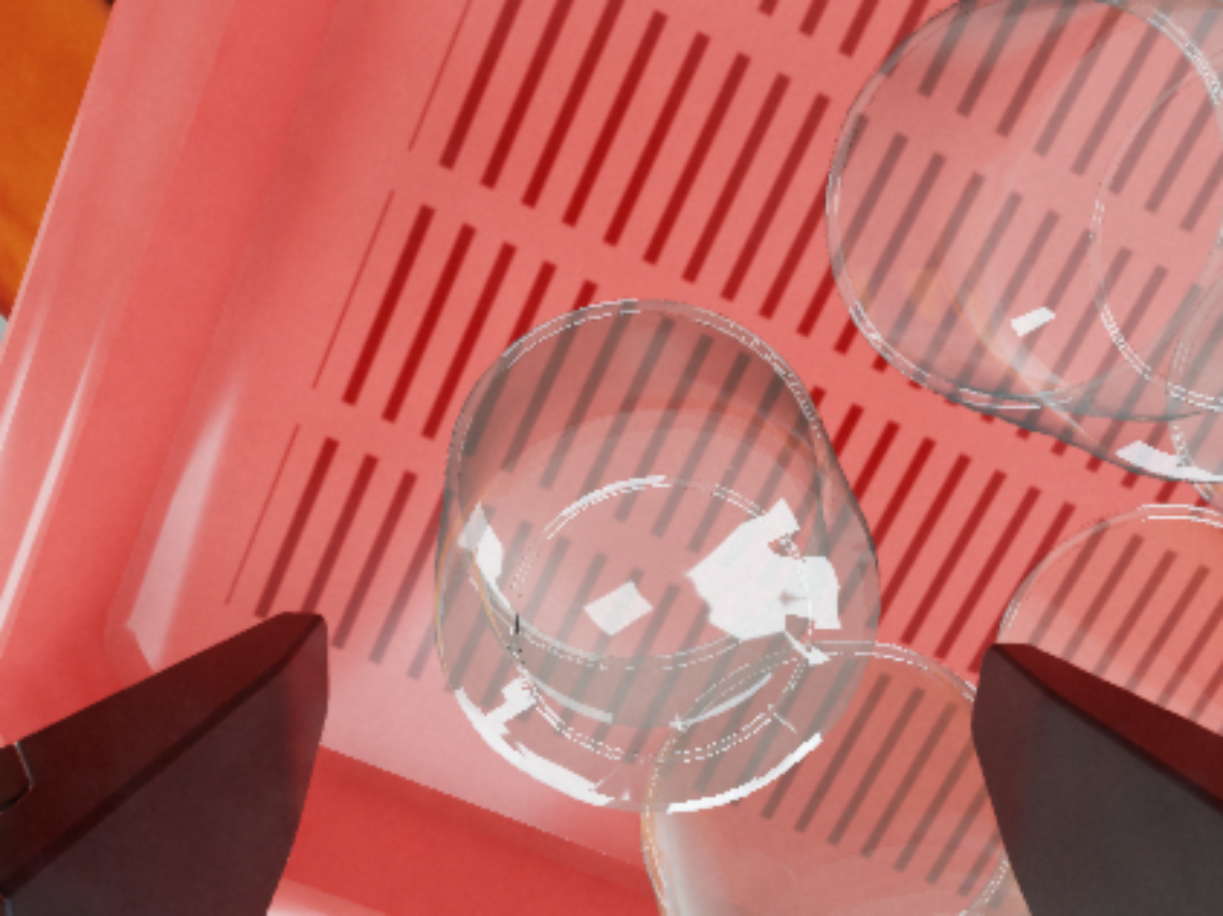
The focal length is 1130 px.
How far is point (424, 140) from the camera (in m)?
0.14
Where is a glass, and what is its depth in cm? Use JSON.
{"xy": [595, 601], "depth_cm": 11.4}
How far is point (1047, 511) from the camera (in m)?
0.16
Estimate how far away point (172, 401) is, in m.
0.15
